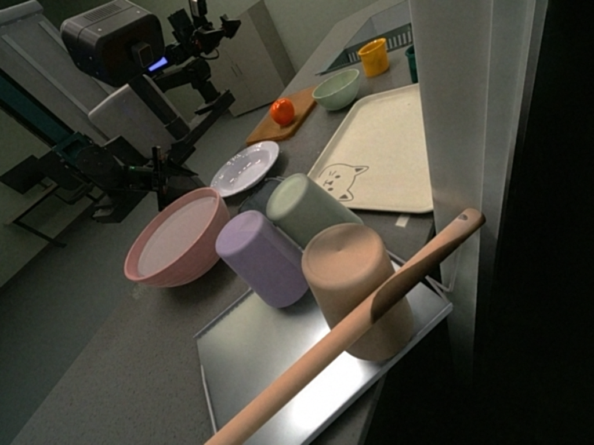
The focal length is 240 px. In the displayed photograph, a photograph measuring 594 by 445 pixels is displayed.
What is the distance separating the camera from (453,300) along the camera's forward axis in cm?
27.3

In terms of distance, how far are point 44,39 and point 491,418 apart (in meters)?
1.720

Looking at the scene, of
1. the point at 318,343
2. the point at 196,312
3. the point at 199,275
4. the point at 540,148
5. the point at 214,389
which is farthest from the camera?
the point at 540,148

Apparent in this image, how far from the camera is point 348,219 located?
29.2cm

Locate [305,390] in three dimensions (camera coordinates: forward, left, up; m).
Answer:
(0.256, -0.009, -0.179)

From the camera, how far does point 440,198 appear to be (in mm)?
181

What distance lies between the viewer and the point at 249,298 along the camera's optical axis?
0.376 metres

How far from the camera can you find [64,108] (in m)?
0.768

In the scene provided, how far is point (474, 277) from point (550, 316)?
2.952 feet

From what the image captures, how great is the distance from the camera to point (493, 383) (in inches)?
29.10

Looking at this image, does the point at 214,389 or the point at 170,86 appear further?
the point at 170,86

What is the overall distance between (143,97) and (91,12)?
198mm

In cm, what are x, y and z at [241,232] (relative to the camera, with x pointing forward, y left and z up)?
(26.7, 6.2, -1.1)

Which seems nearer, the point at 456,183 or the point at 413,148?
the point at 456,183

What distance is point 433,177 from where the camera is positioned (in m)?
0.173

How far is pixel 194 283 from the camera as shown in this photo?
0.487 m

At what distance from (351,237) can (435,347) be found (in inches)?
36.09
